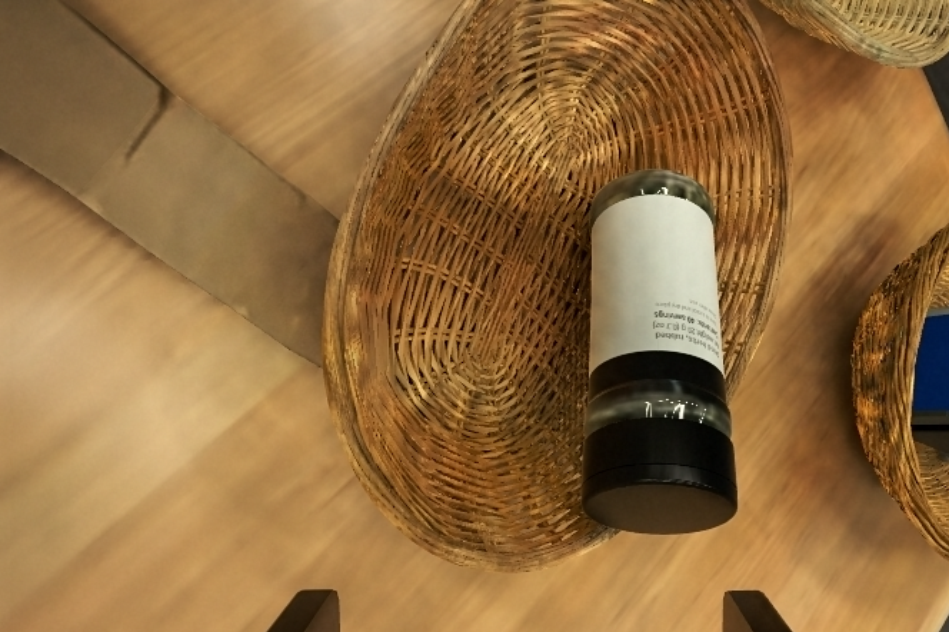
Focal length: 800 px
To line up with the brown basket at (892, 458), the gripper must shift right.
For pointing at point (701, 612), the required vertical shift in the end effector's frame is down.
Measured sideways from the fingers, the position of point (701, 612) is 7 cm to the right.
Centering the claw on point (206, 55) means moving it 10 cm to the left and 13 cm up.
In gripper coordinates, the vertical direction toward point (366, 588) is down.
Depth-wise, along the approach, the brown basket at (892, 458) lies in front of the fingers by 20 cm.
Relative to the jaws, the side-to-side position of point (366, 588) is 6 cm to the left.
